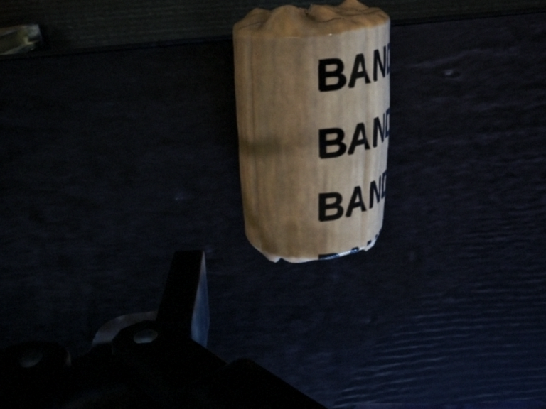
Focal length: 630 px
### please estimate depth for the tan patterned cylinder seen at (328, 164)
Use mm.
195

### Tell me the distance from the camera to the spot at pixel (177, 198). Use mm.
248

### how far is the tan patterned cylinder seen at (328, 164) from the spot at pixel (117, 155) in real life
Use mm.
89

